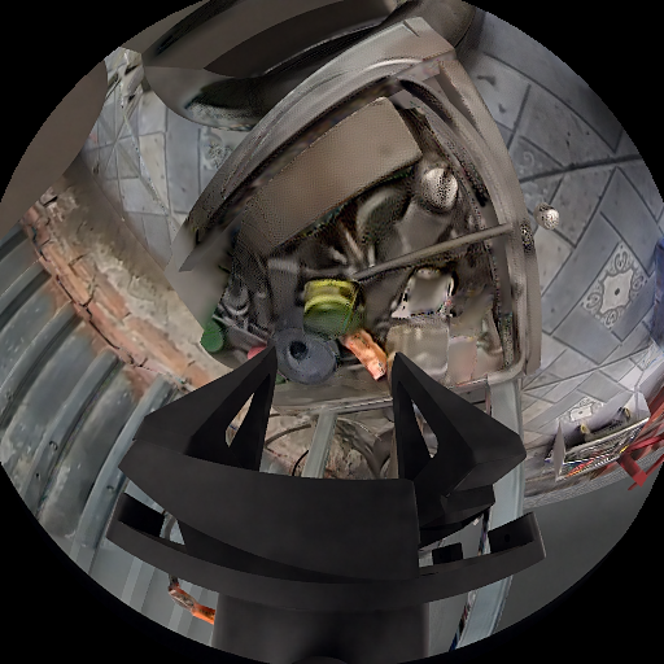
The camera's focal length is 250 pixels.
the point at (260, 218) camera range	14.5cm.
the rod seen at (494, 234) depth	10.4cm.
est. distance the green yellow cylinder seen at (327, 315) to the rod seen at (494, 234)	12.1cm.
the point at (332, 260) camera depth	19.7cm.
